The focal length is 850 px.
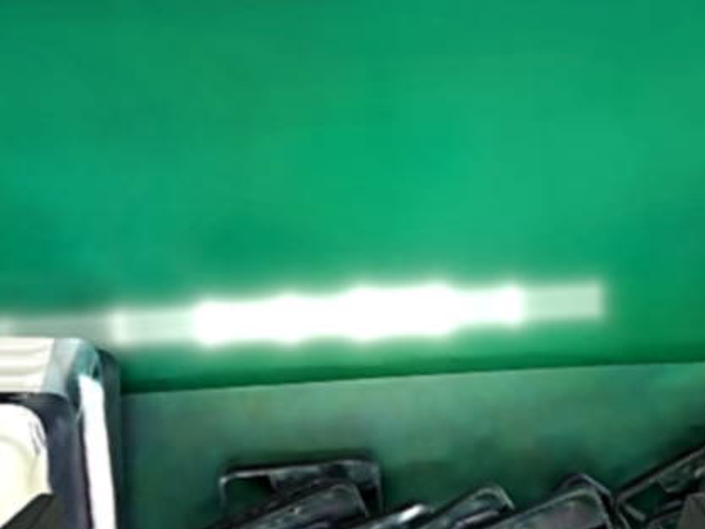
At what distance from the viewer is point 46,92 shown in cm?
39.4

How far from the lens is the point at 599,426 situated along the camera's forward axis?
0.416 m

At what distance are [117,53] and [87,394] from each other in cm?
15.4

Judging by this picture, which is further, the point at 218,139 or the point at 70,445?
the point at 218,139

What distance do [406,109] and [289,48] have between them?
6.0 cm

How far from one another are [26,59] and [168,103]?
67 mm

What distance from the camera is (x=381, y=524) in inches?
15.68

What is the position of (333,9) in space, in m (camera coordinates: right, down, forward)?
(-0.008, -0.115, 0.381)

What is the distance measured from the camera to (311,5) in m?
0.381

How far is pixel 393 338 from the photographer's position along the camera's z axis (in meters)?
0.421

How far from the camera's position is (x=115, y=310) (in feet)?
1.381

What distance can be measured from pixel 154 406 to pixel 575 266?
0.709 feet

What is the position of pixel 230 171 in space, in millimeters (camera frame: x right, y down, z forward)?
(-57, -44, 401)

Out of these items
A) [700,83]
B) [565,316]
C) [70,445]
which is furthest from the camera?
[565,316]

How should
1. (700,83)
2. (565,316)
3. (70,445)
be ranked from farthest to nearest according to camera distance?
(565,316) → (700,83) → (70,445)

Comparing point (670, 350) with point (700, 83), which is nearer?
point (700, 83)

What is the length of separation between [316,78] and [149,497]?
0.738 feet

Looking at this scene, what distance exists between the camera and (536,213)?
40.2 centimetres

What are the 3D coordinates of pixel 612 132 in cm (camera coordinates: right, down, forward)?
(12.1, -6.1, 39.2)

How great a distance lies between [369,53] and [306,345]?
14.5cm

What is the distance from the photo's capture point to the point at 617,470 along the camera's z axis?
1.383 ft

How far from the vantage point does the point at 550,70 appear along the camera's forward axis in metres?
0.385

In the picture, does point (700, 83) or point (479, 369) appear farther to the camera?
point (479, 369)
